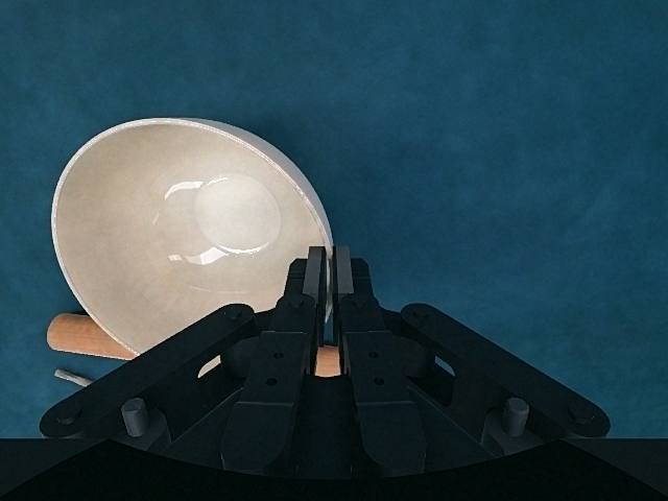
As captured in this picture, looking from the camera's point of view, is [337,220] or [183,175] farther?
[337,220]

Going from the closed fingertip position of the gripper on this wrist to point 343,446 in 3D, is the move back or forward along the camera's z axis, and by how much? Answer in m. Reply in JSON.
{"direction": "back", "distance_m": 0.084}

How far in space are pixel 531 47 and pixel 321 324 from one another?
154 millimetres

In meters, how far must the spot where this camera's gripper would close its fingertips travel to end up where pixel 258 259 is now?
0.07

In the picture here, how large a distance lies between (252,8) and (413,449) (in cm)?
20.4

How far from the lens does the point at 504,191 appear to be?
22.9cm

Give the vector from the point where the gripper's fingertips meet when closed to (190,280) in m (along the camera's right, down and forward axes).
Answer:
(-0.074, 0.006, 0.061)

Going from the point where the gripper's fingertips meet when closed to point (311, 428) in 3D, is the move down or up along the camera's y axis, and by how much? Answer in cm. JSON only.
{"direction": "down", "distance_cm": 2.9}

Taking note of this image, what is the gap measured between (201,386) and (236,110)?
0.497ft

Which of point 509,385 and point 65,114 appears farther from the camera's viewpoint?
point 65,114

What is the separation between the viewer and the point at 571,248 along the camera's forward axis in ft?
0.78

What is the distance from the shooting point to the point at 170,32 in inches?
8.77

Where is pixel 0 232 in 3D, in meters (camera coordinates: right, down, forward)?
(-0.220, -0.012, 0.298)

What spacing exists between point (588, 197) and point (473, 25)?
0.329 feet

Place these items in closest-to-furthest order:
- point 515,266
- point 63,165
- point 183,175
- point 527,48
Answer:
point 527,48 < point 183,175 < point 515,266 < point 63,165

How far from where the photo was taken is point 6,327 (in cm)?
33.7

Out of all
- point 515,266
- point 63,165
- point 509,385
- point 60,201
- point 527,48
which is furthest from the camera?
point 63,165

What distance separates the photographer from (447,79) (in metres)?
0.21

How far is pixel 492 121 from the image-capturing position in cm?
21.6

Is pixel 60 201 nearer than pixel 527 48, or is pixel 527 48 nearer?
pixel 60 201

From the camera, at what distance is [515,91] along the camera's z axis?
20.8cm

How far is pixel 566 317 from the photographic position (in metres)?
0.26

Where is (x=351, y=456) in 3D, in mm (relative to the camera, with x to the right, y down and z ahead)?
(3, 42, 92)

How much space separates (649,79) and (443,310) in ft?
0.49

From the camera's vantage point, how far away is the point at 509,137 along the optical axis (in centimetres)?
21.7

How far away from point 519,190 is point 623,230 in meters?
0.06

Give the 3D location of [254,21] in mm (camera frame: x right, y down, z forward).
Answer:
(-38, -108, 214)
